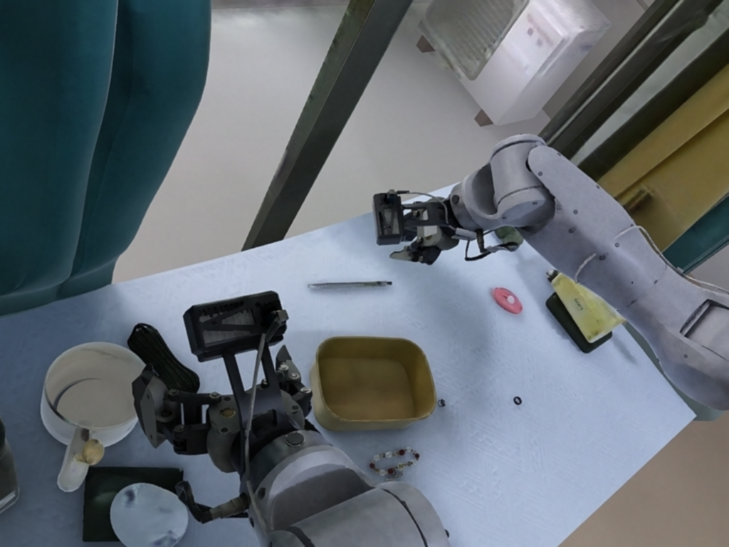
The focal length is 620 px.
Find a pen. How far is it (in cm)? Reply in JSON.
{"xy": [346, 285], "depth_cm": 95.7}
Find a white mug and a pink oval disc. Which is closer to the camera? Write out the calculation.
White mug: pixel (107, 370), depth ≈ 73.9 cm
Pink oval disc: pixel (512, 302), depth ≈ 106.9 cm
Compare the depths: 73.9 < 106.9
Closer: white mug
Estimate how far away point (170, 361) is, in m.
0.768
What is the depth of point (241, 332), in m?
0.440
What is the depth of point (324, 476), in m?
0.427
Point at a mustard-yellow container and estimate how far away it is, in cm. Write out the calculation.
Position in the image: (345, 389)
Opposite edges: (310, 385), (433, 380)
Size in pixels = √((433 − 310)² + (385 − 380)²) = 123 px
Real size ≈ 17.3 cm
Distance = focal length × real size / size in pixels = 620 × 17.3 / 123 = 87.2 cm
